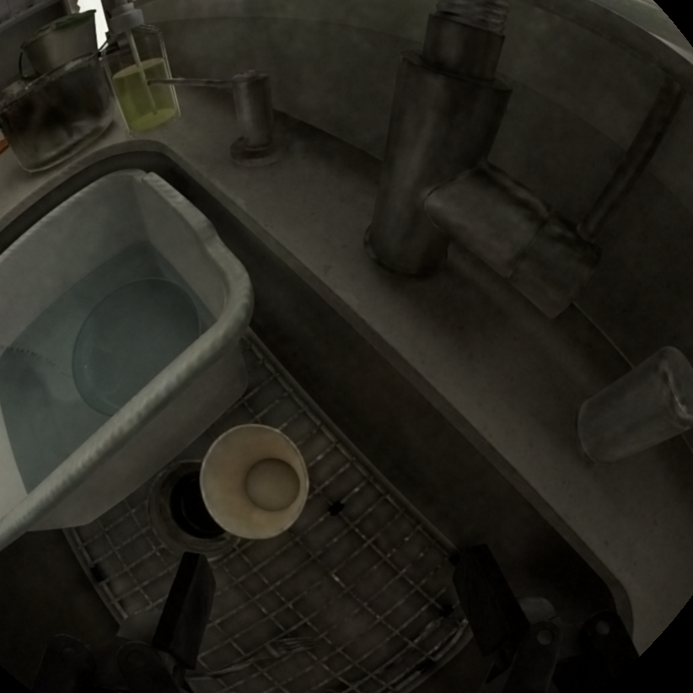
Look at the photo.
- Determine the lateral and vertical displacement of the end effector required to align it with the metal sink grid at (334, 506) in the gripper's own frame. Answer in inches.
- 0.5 in to the right; 6.2 in down
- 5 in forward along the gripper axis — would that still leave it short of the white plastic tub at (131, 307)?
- Yes
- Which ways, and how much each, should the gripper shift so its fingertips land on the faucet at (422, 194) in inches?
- 1.6 in to the right; 4.9 in up; 2.5 in forward
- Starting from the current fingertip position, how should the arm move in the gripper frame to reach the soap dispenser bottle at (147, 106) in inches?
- 7.2 in to the left; 10.4 in up; 8.7 in forward
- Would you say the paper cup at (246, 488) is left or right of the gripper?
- Left
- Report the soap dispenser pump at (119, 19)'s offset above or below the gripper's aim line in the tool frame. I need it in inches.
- 13.5 in up
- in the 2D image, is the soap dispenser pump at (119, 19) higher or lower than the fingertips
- Higher
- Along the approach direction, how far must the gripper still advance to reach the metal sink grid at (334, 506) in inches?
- 7.0 in
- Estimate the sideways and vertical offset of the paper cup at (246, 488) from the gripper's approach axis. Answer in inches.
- 3.2 in to the left; 5.5 in down
